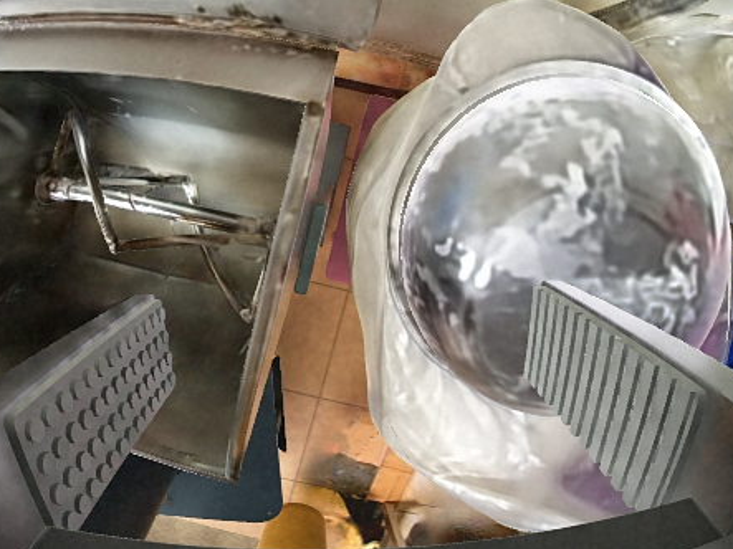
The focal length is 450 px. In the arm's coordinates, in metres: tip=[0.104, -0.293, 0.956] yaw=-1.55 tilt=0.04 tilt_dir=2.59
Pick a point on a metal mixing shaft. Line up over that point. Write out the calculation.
Metal mixing shaft: at (96, 187)
Going straight down, the gripper lands at: (341, 180)
Gap right in the image ≈ -0.250 m
Gap up in the image ≈ 0.039 m
Image right, in the arm's axes = (cos(yaw), sin(yaw)) = (cos(-1.55), sin(-1.55)) = (0.021, -1.000)
Image up, in the arm's axes = (-sin(yaw), cos(yaw)) = (1.000, 0.021)
Move = gap right · image right + gap up · image up = -0.250 · (0.021, -1.000) + 0.039 · (1.000, 0.021) = (0.034, 0.251) m
Goal = tip + move = (0.104, -0.293) + (0.034, 0.251) = (0.138, -0.042) m
Distance to move = √(0.034² + 0.251²) = 0.253 m
Lined up before moving (within 0.02 m)? 0.253 ≥ 0.02, so no
